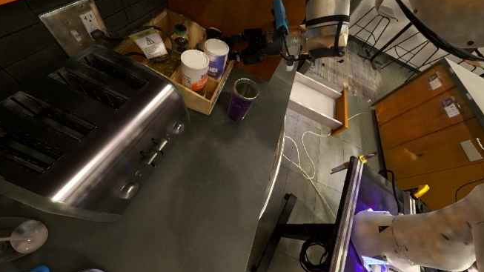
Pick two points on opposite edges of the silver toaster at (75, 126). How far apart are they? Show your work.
Real size ~ 31.7 cm
Endpoints: (41, 210), (108, 48)
Size in pixels = sqrt((108 - 41)**2 + (210 - 48)**2) = 175 px
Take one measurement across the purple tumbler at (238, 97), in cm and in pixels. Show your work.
Real size ~ 7.2 cm
Endpoints: (231, 94), (251, 105)
Size in pixels = sqrt((251 - 231)**2 + (105 - 94)**2) = 23 px
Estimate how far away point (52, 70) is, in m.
0.32
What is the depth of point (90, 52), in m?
0.36
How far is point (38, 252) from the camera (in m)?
0.33
